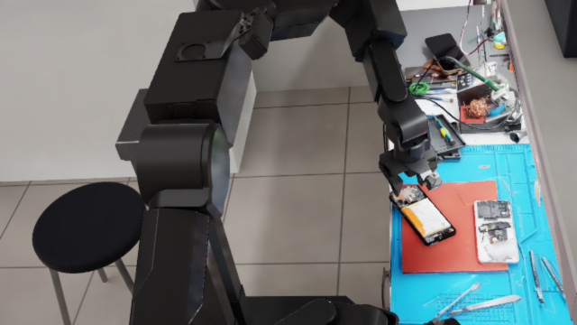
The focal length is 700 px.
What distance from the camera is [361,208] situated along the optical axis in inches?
101.71

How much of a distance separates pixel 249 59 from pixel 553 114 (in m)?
0.52

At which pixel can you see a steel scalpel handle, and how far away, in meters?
(479, 306), 1.283 meters

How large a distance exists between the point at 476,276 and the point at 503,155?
0.35 metres

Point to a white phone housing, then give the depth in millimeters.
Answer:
(491, 255), 1356 millimeters

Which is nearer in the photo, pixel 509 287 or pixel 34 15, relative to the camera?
pixel 509 287

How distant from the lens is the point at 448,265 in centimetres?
135.6

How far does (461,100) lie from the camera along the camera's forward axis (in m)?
1.66

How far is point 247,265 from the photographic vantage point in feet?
8.06

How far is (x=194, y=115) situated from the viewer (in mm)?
1024

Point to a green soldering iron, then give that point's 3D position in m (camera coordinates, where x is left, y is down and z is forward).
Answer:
(487, 81), at (-0.450, -0.183, 1.572)

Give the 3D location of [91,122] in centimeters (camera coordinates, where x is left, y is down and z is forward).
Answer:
(77.1, -15.7, 272.0)

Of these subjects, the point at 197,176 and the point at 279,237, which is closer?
the point at 197,176

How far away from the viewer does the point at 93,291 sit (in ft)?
8.11

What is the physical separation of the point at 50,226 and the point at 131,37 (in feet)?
2.46

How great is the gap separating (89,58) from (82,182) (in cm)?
63.8

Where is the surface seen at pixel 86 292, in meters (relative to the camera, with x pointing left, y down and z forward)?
(0.721, 0.461, 2.475)

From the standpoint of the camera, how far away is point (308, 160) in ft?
9.27

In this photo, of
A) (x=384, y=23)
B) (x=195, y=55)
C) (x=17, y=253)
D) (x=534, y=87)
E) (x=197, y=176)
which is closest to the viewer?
(x=197, y=176)

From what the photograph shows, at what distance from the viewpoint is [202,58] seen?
3.568ft
